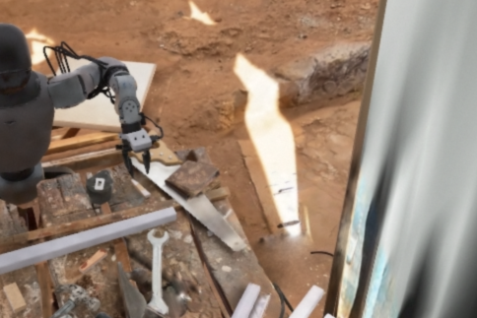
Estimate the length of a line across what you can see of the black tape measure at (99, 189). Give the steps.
True size ≈ 8.9 cm
Endpoints: (99, 171), (99, 204)
Size in the image = 204 - 171 = 33 px
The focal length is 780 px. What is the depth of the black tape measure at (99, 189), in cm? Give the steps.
Depth = focal length × true size / size in the image = 780 × 8.9 / 33 = 210.4 cm
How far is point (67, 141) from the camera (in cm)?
262.4
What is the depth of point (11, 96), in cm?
179.7
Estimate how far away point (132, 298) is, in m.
1.716
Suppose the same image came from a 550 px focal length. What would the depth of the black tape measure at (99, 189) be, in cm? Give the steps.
Depth = focal length × true size / size in the image = 550 × 8.9 / 33 = 148.3 cm
